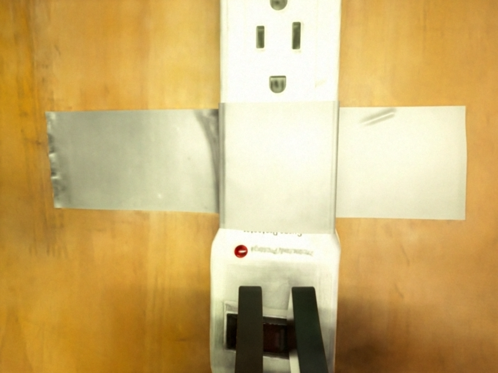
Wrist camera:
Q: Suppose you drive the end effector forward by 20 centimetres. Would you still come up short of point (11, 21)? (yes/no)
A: No
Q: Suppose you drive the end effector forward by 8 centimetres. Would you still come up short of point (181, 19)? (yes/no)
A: Yes
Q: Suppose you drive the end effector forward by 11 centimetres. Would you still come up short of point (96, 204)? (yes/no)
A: No
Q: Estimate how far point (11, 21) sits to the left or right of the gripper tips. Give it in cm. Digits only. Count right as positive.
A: -12.1
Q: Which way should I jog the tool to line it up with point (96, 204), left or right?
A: left
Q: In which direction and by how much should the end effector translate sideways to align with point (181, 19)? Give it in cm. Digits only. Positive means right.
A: -3.8
